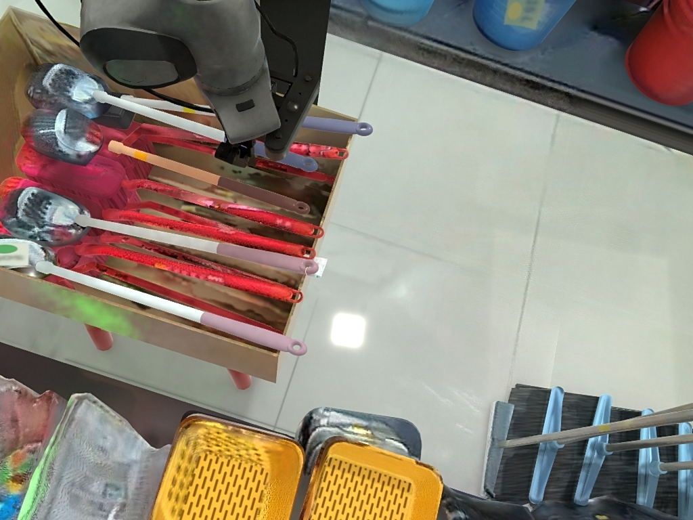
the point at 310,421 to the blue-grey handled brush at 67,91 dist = 28 inches
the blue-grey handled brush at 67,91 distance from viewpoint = 37 inches
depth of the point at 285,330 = 30 inches
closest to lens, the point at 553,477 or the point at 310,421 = The point at 310,421
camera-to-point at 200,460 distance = 37 inches
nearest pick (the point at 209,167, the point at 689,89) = The point at 209,167
